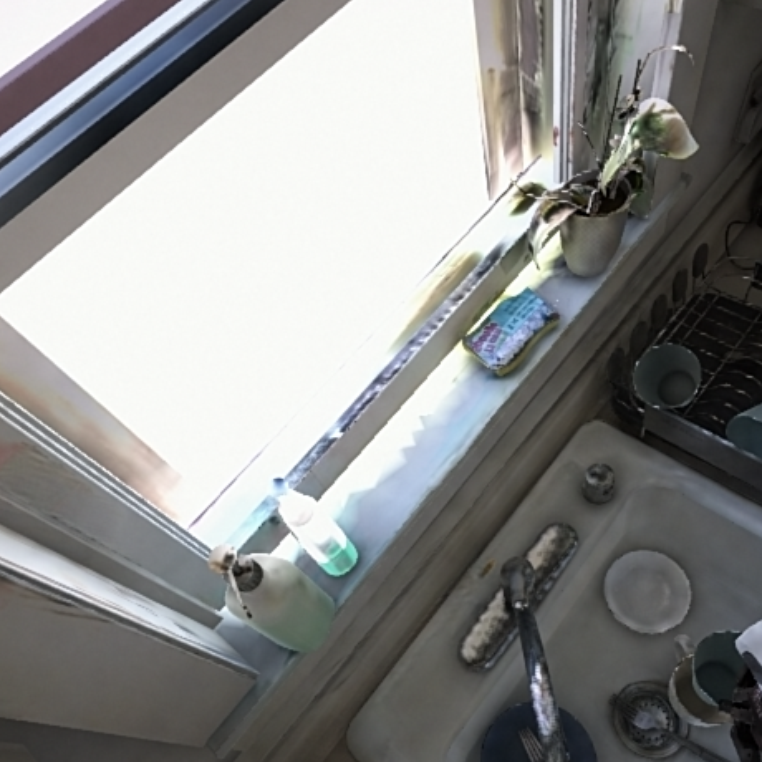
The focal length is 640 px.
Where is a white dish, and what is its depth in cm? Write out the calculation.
Pixel: (646, 590)
Edge pixels: (618, 621), (676, 563)
Apparent size = √((676 − 618)² + (621 − 563)²) = 82 px
Physical size ≈ 13.8 cm
Distance = focal length × physical size / apparent size = 640 × 13.8 / 82 = 107.7 cm
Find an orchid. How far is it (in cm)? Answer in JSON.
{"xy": [585, 254], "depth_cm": 79.4}
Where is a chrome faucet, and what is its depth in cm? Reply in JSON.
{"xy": [552, 719], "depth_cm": 70.0}
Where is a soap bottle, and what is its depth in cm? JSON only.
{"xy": [295, 507], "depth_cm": 59.6}
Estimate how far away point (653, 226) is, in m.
0.87
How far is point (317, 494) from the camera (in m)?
0.74
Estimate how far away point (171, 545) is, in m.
0.59
